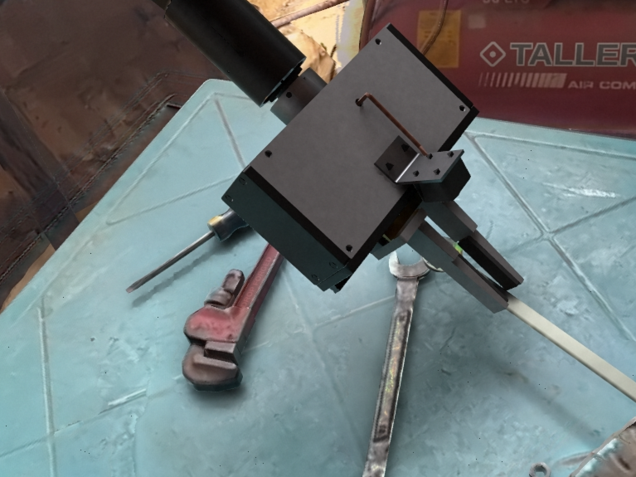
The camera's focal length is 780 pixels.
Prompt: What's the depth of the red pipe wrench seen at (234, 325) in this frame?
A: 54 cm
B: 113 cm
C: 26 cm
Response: A: 54 cm

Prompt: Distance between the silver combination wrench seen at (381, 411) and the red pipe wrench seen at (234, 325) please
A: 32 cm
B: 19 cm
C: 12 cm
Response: C: 12 cm

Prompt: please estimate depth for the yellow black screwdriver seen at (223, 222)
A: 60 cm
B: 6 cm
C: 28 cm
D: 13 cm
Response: A: 60 cm

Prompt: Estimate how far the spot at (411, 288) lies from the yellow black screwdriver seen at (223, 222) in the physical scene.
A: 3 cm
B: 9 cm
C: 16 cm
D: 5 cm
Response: C: 16 cm

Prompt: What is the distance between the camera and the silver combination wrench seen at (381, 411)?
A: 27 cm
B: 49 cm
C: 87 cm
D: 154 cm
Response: B: 49 cm

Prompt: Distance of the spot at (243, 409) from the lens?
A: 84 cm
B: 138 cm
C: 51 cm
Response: C: 51 cm

